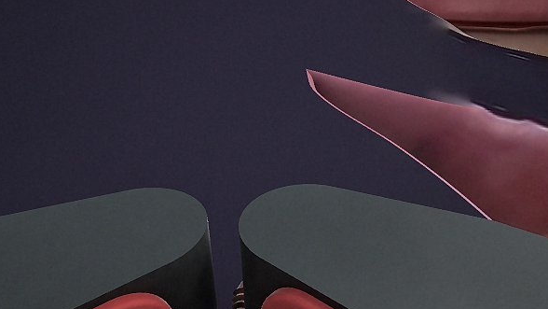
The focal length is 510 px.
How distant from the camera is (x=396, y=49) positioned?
12.29 inches

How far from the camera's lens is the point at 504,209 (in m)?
0.284

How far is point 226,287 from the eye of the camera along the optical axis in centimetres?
18.3

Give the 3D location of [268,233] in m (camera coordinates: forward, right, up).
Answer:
(0.087, -0.001, -0.014)

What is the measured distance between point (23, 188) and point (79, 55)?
0.376 feet

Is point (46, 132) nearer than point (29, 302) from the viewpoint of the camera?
No

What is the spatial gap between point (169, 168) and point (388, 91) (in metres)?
0.126

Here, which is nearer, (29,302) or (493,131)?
(29,302)

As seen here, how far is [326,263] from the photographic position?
0.079m

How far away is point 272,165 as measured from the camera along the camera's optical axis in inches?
9.13

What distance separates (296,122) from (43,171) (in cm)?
12.1

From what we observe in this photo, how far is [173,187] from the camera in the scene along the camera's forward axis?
0.223 metres

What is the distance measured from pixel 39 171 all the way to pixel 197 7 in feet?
0.579

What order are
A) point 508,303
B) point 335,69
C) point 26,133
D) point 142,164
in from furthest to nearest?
point 335,69 → point 26,133 → point 142,164 → point 508,303

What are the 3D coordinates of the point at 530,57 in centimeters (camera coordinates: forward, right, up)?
(30.2, 15.5, 5.8)

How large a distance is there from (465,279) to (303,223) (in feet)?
0.093

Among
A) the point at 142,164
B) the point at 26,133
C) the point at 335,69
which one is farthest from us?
the point at 335,69

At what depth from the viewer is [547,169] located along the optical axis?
0.854 feet

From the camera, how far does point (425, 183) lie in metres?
0.219

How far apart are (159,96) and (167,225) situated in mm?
197

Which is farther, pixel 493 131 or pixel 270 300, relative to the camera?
pixel 493 131

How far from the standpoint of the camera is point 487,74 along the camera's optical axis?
0.950 feet

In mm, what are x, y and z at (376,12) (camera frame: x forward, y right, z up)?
(350, 70, 98)
